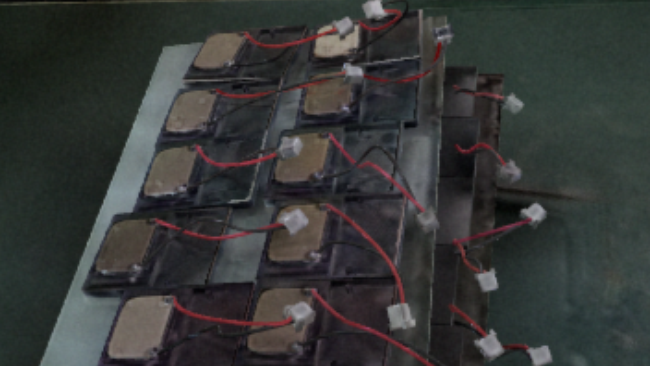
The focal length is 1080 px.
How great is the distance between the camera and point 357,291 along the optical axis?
0.223 m

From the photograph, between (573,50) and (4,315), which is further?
(573,50)

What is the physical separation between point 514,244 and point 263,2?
0.150 metres

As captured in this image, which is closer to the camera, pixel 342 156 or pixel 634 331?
pixel 342 156

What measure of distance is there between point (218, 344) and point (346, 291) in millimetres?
29

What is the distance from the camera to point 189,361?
0.220 m

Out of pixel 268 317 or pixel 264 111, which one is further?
pixel 264 111

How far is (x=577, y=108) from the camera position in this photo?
0.367m

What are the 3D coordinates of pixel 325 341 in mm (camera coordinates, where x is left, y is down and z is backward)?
(0, 31, -215)

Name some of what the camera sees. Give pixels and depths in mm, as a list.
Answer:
- flat black module (362, 317): 218 mm

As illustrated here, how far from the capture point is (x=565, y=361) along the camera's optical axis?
29.0cm

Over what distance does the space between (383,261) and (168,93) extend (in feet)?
0.323

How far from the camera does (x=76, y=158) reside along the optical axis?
0.349 metres

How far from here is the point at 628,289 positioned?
30.9cm

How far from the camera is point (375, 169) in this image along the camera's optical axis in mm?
249

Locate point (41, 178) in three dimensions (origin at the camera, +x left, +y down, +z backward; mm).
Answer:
(91, -1, -342)

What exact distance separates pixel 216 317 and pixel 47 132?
0.155 metres

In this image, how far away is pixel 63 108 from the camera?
367 mm
